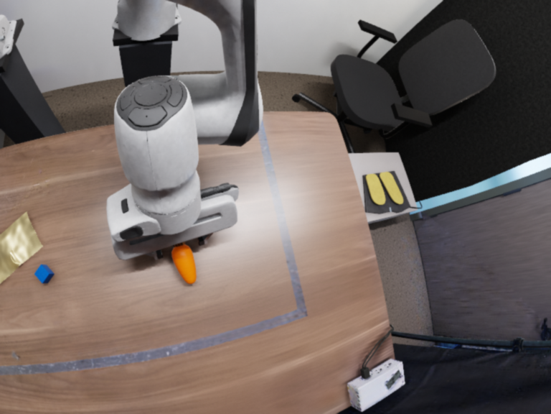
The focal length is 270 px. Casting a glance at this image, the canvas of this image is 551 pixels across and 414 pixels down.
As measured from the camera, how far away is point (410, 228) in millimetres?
1858

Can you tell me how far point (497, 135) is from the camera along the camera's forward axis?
1.101 metres

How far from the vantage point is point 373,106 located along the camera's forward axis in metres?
1.325

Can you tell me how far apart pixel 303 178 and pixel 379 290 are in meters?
0.326

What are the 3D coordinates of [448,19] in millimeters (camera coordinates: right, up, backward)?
(1072, 1160, -1143)

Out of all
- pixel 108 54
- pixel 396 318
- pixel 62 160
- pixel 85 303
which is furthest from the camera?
pixel 396 318

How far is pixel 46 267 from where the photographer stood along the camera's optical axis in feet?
1.187

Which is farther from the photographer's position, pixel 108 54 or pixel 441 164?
pixel 441 164

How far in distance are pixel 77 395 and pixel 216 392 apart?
0.927 ft

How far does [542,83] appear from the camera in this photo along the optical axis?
0.765 meters

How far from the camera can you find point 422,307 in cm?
173.8

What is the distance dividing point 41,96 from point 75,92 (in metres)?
0.748

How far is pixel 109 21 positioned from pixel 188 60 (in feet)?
1.858

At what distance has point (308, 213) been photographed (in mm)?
584

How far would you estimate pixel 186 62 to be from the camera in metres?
1.431

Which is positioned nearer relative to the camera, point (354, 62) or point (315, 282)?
point (315, 282)

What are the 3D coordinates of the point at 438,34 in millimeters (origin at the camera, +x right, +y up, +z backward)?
(908, 960, -1105)
